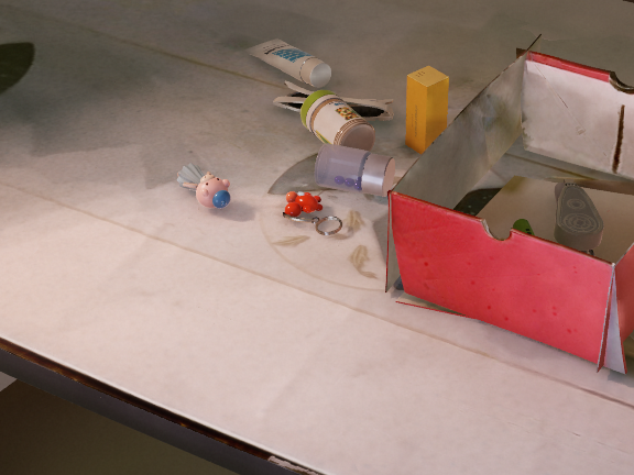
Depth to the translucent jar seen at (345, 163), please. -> Maybe 1.50 m.
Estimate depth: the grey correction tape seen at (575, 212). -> Close to 1.43 m.
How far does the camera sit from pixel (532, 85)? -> 1.53 m or so.
